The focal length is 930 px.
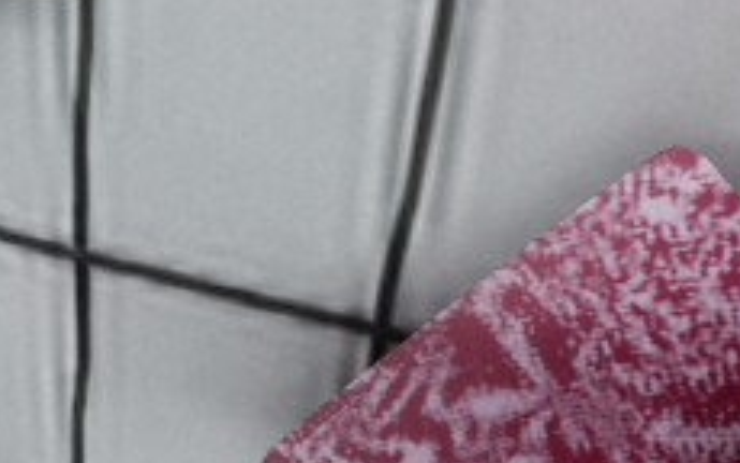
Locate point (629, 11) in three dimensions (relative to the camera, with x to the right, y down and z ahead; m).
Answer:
(0.024, -0.020, 0.092)

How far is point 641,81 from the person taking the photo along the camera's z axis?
94mm

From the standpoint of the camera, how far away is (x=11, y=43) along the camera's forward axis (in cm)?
10.6

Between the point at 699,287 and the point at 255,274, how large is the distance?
0.048 meters

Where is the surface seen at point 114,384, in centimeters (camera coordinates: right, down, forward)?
(-3.4, 2.0, 11.9)

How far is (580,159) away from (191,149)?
0.042 metres

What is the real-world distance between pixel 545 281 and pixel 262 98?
0.117ft

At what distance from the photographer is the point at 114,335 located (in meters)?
0.116

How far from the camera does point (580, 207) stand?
95mm

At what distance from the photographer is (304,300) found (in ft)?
0.358

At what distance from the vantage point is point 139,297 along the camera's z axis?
0.373 ft

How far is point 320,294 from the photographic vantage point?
10.8 centimetres

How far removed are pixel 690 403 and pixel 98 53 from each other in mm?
74

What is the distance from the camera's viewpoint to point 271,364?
11.3 cm

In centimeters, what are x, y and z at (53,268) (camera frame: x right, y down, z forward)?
(-4.0, 0.5, 11.5)

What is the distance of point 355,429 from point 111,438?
0.126 feet

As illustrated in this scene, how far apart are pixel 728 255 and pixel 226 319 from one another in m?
0.055

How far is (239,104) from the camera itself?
10.3 centimetres
